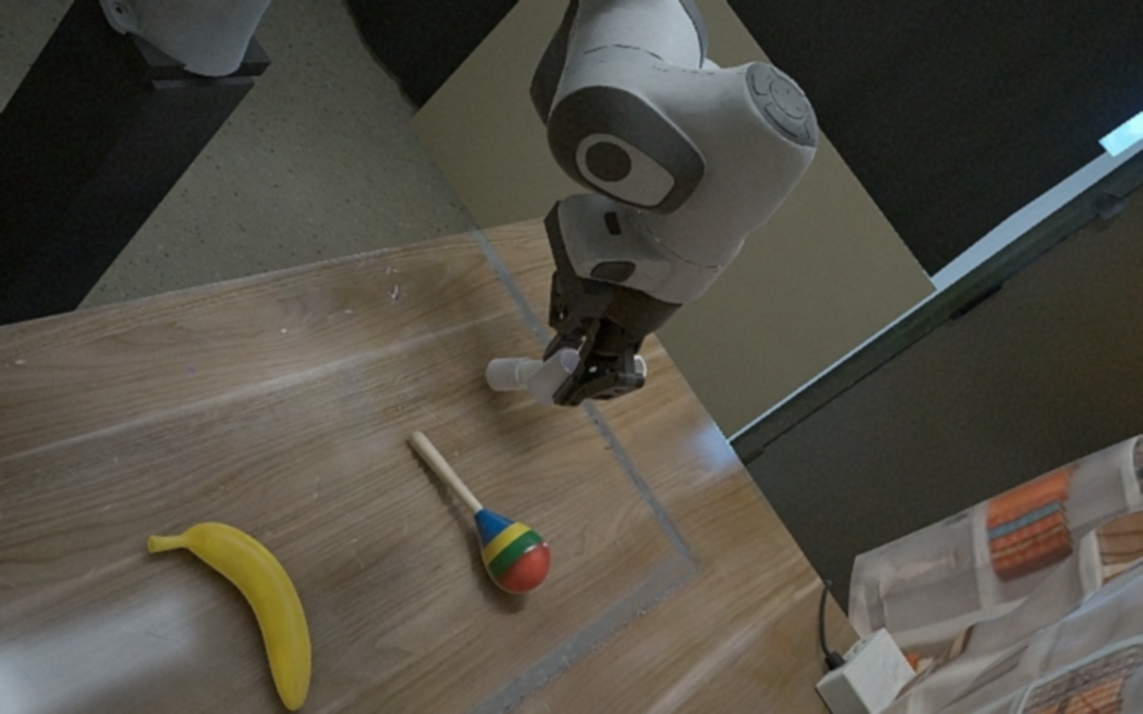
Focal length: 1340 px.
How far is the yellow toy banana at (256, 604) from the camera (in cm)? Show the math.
Real size ≈ 14.4 cm
Edges: (189, 528), (310, 666)
Apparent size = √((310 - 189)² + (666 - 528)²) = 184 px
Depth = focal length · real size / apparent size = 1340 · 14.4 / 184 = 104.9 cm
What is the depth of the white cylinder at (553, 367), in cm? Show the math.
Real size ≈ 5.3 cm
Edges: (534, 399), (567, 346)
Apparent size = √((567 - 534)² + (399 - 346)²) = 62 px
Depth = focal length · real size / apparent size = 1340 · 5.3 / 62 = 114.5 cm
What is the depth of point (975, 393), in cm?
275.5
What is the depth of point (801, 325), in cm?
284.0
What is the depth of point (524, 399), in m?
1.471
